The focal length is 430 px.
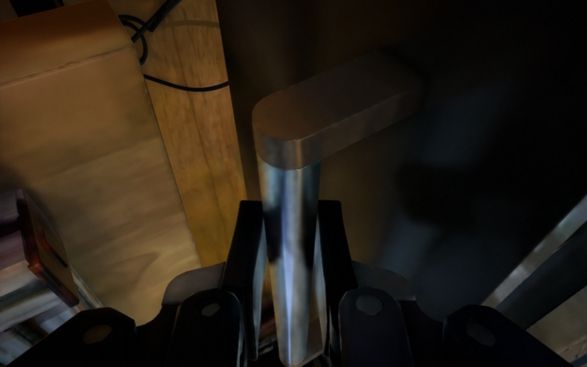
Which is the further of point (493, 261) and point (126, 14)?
point (126, 14)

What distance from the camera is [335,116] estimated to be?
77mm

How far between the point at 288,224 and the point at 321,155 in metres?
0.023

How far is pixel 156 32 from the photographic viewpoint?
974 mm

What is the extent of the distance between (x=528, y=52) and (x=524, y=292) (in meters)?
0.506

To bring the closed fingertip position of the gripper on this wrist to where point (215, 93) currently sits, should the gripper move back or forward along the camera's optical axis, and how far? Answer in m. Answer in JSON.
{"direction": "forward", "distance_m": 1.060}

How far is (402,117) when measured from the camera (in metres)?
0.087

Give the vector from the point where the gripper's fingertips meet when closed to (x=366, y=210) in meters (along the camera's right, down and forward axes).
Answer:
(0.023, -0.006, 0.004)

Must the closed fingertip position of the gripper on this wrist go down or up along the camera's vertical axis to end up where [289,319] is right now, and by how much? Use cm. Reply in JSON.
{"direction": "down", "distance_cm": 3.4}

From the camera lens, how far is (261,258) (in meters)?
0.109

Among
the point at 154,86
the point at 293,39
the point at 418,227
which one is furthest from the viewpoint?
the point at 154,86

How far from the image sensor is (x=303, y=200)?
9.0 cm

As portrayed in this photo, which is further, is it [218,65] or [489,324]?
[218,65]

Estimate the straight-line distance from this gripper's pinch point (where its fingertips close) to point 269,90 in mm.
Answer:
65

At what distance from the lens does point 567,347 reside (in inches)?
17.41

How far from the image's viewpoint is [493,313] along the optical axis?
0.080 meters

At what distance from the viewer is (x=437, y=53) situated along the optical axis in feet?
0.252

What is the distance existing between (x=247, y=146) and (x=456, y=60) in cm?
17.4

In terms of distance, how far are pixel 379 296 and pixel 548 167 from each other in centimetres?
3.7

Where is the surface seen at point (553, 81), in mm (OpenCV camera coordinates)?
(35, -14, 59)

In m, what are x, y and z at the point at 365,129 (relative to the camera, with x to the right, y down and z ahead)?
(0.014, -0.010, 0.083)

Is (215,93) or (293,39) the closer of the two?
(293,39)

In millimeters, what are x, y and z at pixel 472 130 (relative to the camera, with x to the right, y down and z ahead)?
(32, -9, 77)

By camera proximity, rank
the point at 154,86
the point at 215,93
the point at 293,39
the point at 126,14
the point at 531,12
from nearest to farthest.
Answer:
the point at 531,12, the point at 293,39, the point at 126,14, the point at 154,86, the point at 215,93

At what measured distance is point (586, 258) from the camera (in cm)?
39.6

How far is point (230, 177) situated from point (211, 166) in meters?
0.111
